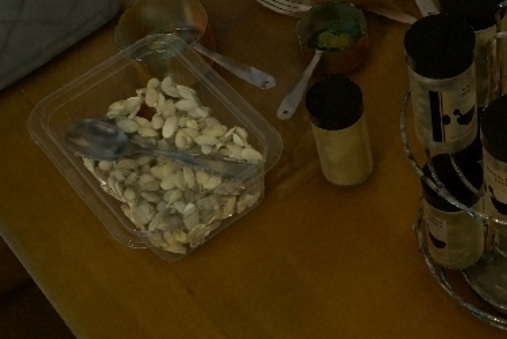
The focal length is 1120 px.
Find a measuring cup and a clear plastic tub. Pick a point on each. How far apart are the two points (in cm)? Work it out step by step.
Measuring cup: pixel (322, 12), depth ≈ 100.4 cm
Clear plastic tub: pixel (185, 62), depth ≈ 92.6 cm
Gap in the image plane ≈ 12.0 cm
Depth gap = 100.4 - 92.6 = 7.8 cm
Straight-line distance = √(gap in the image plane² + depth gap²) = √(12.0² + 7.8²) = 14.3 cm
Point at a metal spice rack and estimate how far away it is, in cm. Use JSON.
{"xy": [503, 285], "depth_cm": 82.7}
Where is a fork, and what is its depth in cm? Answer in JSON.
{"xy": [302, 10], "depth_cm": 103.5}
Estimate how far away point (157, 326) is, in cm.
84.6
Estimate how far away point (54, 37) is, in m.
1.029
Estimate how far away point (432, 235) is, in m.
0.812
